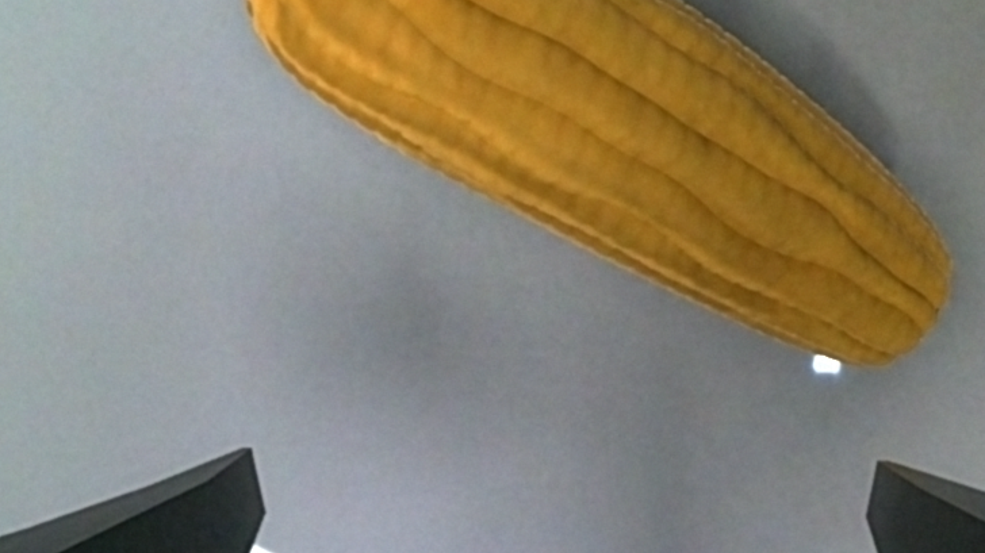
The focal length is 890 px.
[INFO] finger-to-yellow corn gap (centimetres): 7.2
